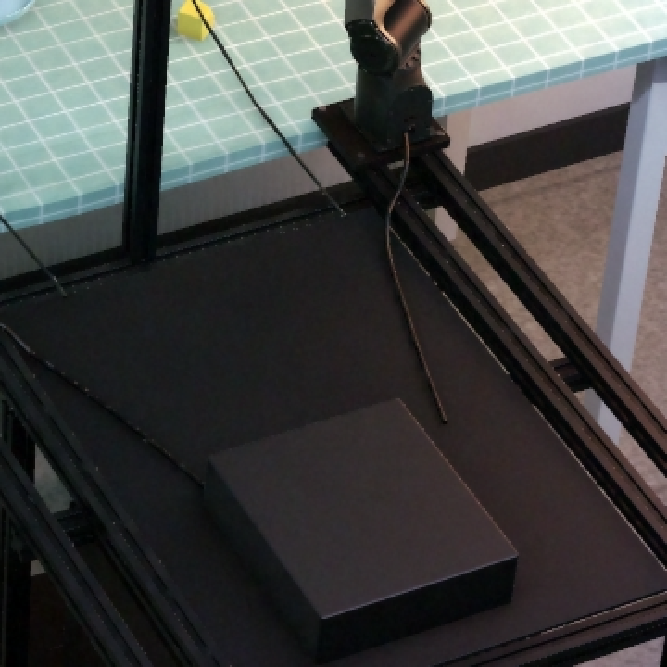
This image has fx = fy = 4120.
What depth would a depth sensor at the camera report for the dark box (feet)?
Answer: 14 feet.
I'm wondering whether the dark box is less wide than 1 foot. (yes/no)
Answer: Yes.
